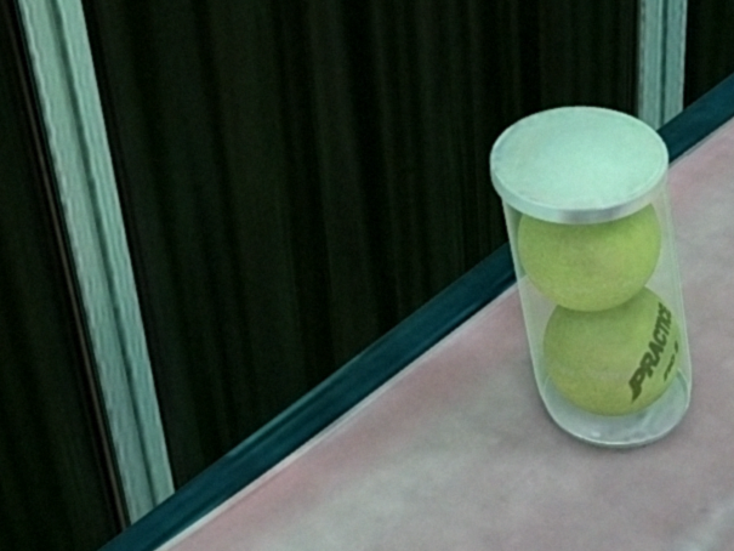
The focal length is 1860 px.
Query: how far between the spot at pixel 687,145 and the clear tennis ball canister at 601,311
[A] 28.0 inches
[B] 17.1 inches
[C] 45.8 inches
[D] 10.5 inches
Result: D
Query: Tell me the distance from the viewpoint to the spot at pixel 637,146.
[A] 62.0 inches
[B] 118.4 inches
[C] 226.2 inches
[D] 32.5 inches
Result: D
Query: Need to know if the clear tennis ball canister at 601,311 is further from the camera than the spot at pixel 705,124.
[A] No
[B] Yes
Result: A
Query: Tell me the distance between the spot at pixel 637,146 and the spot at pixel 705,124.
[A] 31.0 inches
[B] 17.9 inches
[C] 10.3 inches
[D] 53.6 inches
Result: C
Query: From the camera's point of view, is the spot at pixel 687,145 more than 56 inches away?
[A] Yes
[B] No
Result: B
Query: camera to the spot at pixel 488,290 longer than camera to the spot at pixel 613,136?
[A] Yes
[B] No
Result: A
